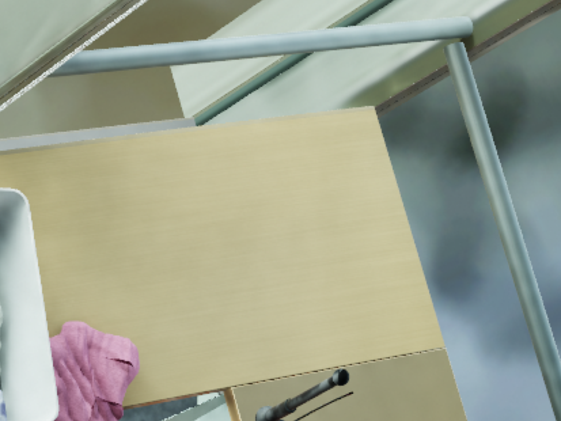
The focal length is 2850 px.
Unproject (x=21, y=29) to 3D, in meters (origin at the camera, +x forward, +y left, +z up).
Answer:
(4.382, 0.399, 0.279)

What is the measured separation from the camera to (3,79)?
444.1 cm

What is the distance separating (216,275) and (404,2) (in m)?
0.719

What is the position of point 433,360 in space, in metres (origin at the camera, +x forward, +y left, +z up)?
(5.020, -0.271, -0.265)

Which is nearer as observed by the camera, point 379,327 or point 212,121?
point 379,327

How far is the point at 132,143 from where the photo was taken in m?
4.814

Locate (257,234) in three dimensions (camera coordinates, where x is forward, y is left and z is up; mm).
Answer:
(4897, 40, -41)

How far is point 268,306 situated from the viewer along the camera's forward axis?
486.1 cm

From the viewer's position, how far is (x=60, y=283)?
464.8cm

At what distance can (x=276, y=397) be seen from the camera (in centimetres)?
481.0

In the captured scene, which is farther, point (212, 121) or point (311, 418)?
point (212, 121)

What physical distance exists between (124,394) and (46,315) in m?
0.181

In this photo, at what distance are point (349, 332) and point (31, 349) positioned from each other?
0.708 meters

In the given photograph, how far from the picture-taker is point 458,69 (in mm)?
5030

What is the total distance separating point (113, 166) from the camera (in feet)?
15.676

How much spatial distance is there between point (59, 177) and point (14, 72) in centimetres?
34.2

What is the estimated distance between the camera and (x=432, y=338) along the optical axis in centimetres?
503.3

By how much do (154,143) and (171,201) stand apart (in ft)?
0.347

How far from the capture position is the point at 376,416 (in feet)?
16.117

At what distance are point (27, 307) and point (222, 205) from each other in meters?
0.536
